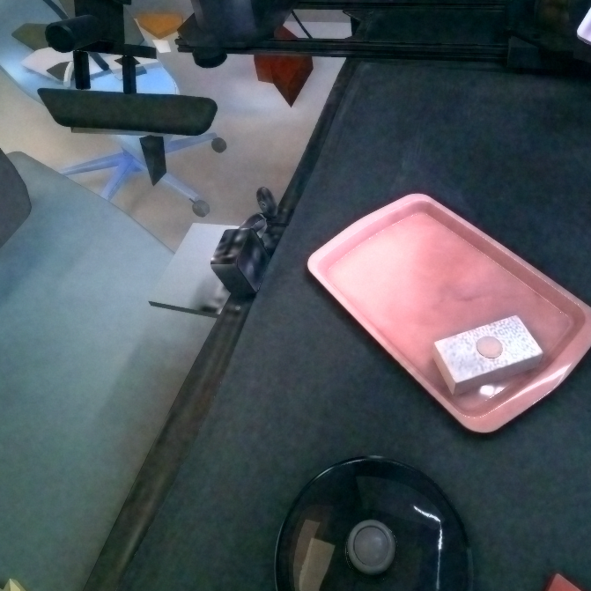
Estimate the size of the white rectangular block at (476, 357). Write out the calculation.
Physical span ≈ 7.4 cm
Edge pixels: (439, 370), (532, 338)
Span in pixels = √((532 − 439)² + (370 − 338)²) = 98 px
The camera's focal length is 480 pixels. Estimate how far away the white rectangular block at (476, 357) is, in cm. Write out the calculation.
Depth = focal length × physical span ÷ span in pixels = 480 × 7.4 ÷ 98 = 36.2 cm
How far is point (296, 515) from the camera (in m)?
0.303
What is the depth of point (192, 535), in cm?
31.2
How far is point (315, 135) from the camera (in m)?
0.597
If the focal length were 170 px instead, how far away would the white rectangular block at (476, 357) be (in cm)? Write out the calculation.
Depth = focal length × physical span ÷ span in pixels = 170 × 7.4 ÷ 98 = 12.8 cm
